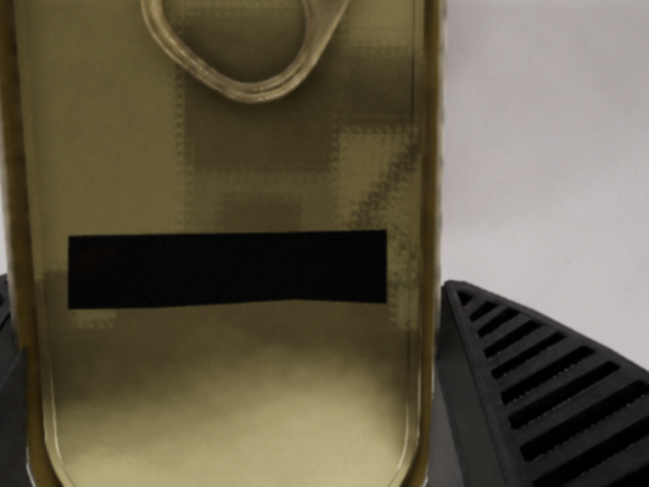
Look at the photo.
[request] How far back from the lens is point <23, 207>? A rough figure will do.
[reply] ~10 centimeters
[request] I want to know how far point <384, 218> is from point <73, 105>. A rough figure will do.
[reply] ~4 centimeters
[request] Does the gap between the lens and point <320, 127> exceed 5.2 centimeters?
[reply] yes
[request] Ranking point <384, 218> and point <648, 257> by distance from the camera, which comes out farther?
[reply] point <648, 257>
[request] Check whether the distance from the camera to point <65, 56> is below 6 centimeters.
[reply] no
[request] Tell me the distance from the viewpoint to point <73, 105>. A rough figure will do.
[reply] ~10 centimeters
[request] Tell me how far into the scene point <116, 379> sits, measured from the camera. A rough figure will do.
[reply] ~11 centimeters
